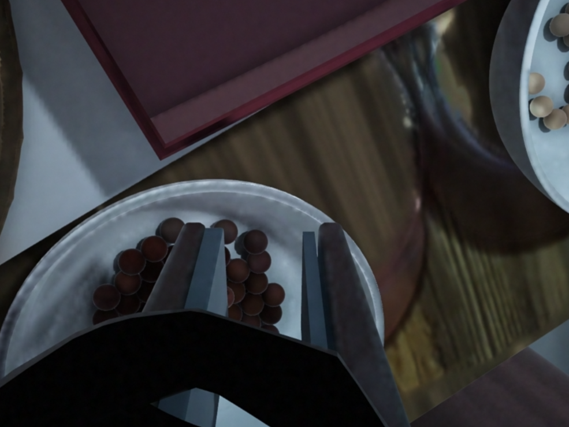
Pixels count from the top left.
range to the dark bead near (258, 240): 0.18m
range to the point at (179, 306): 0.07m
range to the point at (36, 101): 0.16m
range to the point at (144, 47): 0.16m
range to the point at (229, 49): 0.17m
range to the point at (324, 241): 0.09m
